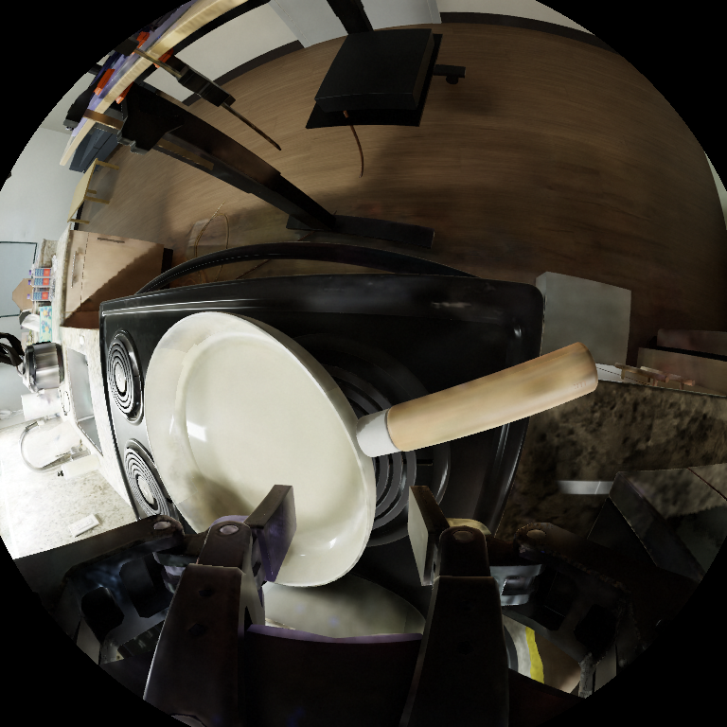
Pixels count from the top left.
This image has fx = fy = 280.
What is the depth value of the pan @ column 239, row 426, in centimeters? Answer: 26.2 cm
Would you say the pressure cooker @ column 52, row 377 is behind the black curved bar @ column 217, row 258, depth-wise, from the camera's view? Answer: Yes
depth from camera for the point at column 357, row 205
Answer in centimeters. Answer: 110.8 cm
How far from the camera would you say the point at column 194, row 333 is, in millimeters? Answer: 244 mm
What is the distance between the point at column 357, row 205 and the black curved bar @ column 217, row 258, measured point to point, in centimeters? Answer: 95.8 cm
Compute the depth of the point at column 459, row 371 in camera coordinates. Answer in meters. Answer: 0.204 m
